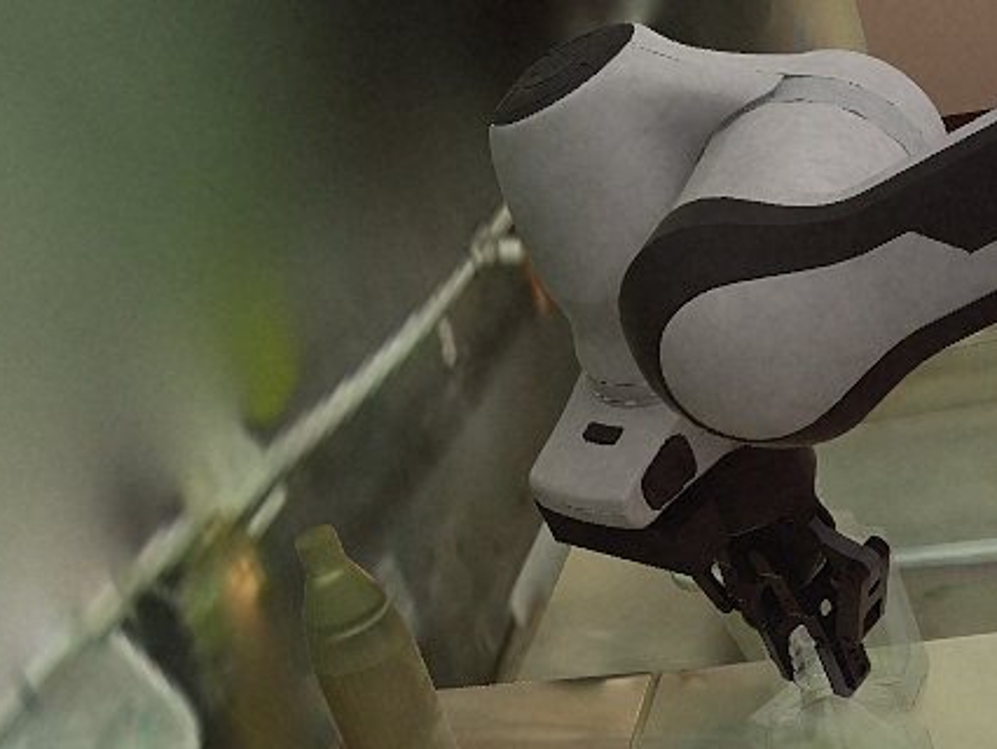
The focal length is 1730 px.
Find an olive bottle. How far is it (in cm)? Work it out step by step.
Position in the image: (380, 745)
Edge pixels: (335, 719), (430, 678)
Size in the image = √((430 − 335)² + (719 − 678)²) = 103 px
Physical size ≈ 7.0 cm
Distance = focal length × physical size ÷ size in the image = 1730 × 7.0 ÷ 103 = 117.6 cm
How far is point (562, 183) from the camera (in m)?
0.68
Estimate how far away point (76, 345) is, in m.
1.11
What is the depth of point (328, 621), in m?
1.15
